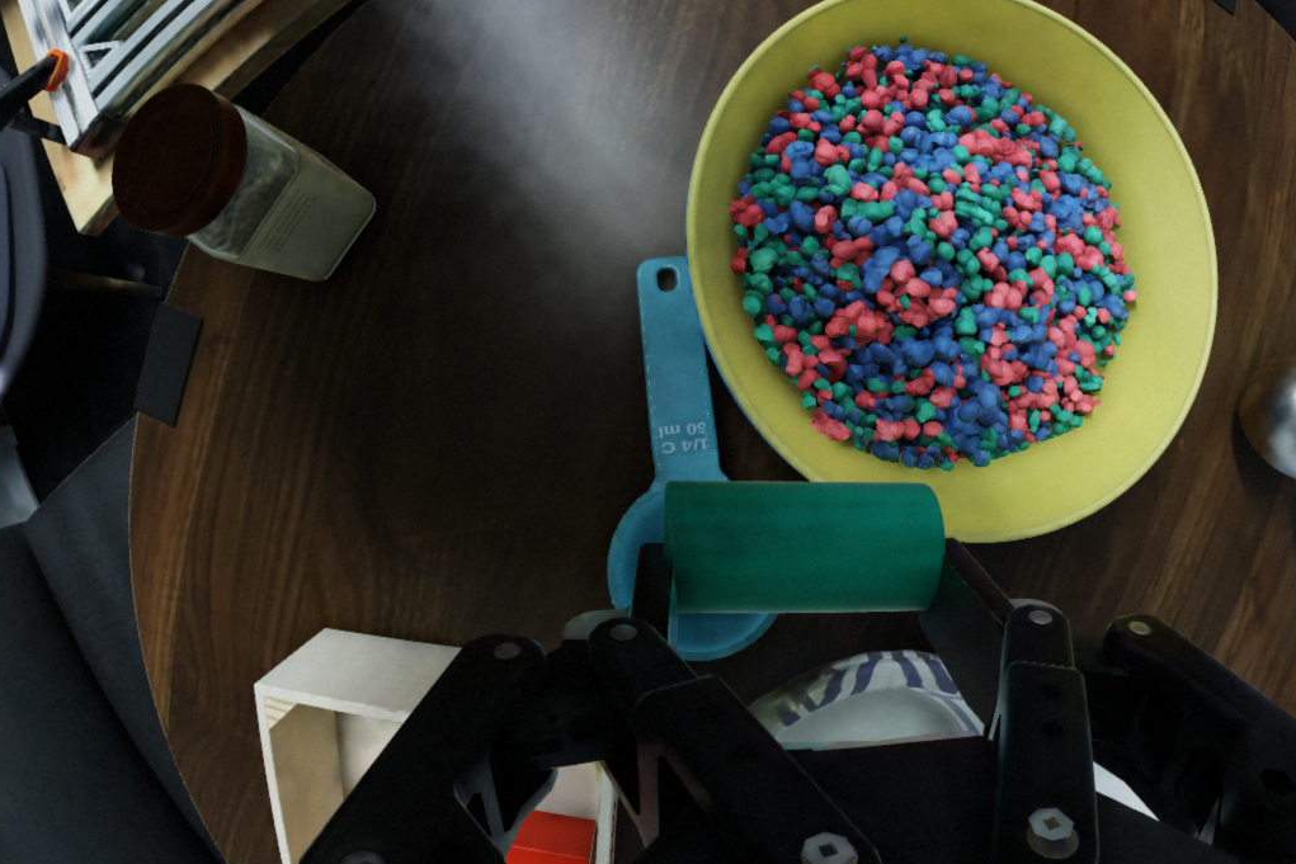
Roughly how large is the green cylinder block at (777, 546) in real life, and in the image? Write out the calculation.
Real span ≈ 6.0 cm
Edge pixels: (663, 546), (945, 546)
Span in pixels = 945 - 663 = 282 px
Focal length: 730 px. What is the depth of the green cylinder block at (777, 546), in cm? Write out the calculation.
Depth = focal length · real span / span in pixels = 730 · 6.0 / 282 = 15.5 cm
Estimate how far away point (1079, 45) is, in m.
0.182
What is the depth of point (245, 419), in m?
0.271
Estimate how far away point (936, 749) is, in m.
0.091
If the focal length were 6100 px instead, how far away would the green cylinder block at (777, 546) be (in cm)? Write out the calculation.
Depth = focal length · real span / span in pixels = 6100 · 6.0 / 282 = 129.8 cm
